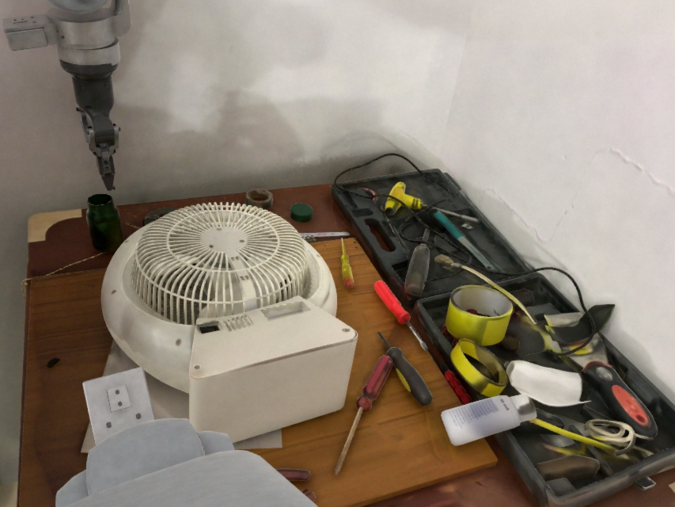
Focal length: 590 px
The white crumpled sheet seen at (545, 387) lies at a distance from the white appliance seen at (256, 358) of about 388 millimeters.
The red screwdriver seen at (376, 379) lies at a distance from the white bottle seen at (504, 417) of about 158 millimeters.
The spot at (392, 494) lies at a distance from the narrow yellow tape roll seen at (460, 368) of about 183 millimeters.
